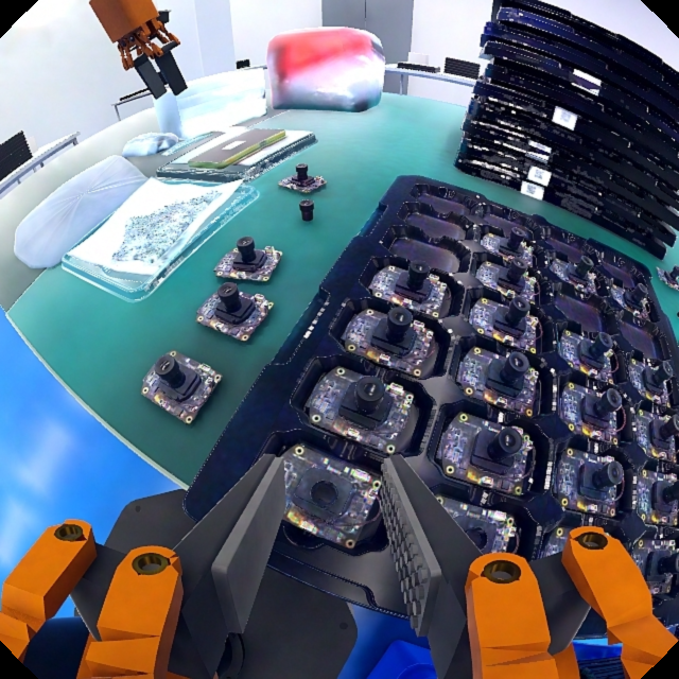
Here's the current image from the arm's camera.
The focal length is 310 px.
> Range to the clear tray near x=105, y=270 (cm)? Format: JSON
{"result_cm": 26}
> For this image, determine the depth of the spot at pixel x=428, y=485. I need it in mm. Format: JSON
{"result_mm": 138}
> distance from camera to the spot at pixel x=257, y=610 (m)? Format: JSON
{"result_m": 0.35}
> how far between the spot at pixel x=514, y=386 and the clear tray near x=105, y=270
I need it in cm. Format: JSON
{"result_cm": 38}
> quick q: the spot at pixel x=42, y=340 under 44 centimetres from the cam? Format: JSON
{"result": true}
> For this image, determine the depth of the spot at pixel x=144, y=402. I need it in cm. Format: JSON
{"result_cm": 18}
